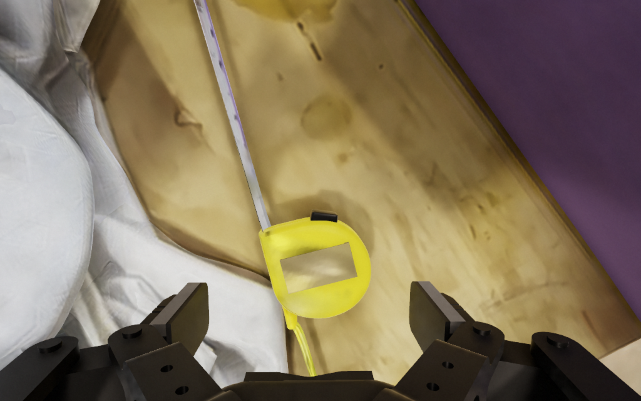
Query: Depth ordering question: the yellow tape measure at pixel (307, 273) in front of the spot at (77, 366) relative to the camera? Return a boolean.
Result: false
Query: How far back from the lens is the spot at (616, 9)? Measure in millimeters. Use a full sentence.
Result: The spot at (616, 9) has a depth from the camera of 108 millimetres.
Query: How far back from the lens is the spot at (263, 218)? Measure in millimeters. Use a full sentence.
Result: In camera coordinates, the spot at (263, 218) has a depth of 203 millimetres.
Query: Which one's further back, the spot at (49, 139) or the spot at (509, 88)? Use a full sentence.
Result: Comparing the spot at (49, 139) with the spot at (509, 88), the object at greater depth is the spot at (509, 88).
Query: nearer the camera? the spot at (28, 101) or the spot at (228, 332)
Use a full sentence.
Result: Of the spot at (28, 101) and the spot at (228, 332), the one in front from the camera's view is the spot at (28, 101).
